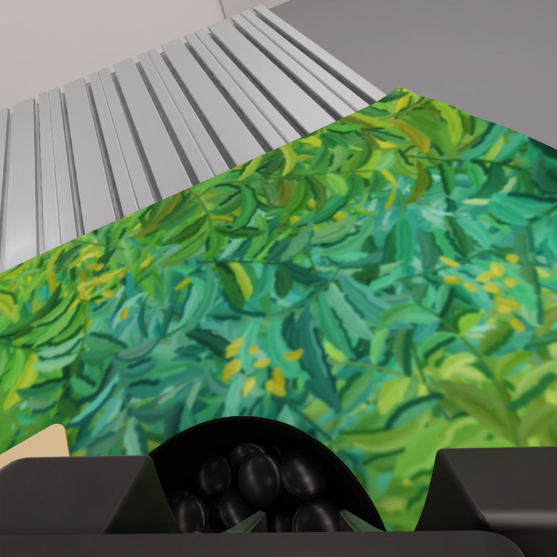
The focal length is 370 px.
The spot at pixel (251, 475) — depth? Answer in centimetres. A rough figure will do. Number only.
17

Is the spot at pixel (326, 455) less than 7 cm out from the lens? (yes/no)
No.

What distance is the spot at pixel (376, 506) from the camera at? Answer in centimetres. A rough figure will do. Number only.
18

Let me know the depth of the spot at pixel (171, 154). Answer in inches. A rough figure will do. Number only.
16

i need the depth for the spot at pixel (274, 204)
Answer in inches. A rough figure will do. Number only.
13

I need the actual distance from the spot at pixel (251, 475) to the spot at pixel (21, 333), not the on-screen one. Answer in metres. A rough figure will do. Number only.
0.24

